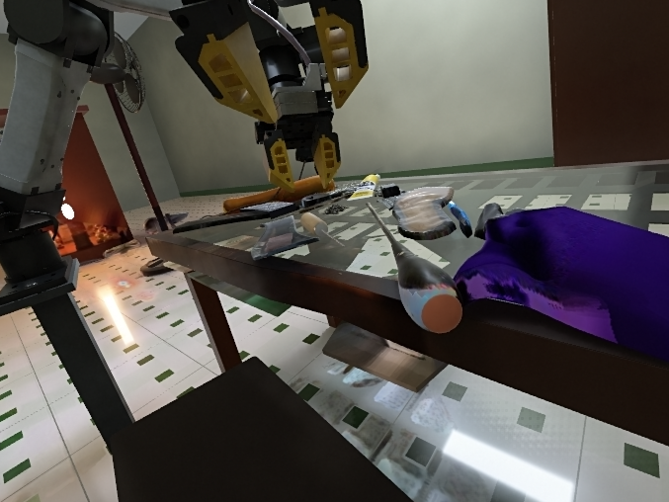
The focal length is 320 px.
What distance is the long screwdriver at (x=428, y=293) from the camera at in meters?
0.178

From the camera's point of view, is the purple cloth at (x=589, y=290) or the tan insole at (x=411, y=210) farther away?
tan insole

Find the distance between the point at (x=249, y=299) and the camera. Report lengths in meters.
0.447

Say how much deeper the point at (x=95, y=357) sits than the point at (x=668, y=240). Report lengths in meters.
0.425

